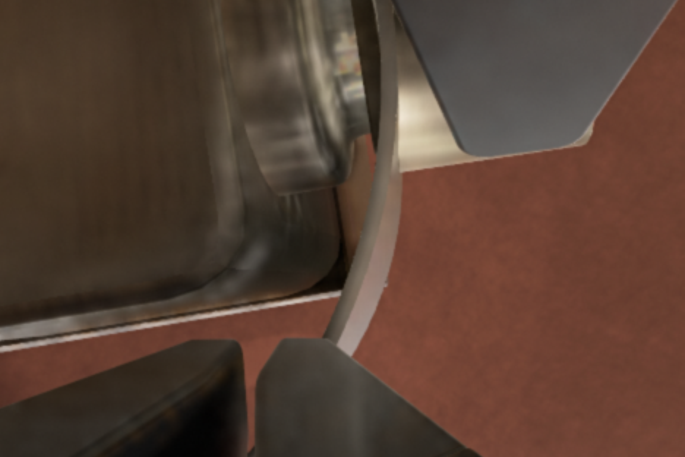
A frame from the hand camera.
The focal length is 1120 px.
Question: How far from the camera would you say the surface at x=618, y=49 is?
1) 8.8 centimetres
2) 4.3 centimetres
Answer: 1

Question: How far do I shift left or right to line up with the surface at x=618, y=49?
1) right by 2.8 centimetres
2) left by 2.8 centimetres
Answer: 1

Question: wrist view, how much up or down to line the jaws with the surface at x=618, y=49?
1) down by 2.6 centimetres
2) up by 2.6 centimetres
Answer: 2

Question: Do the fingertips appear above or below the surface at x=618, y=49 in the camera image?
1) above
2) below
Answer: 2

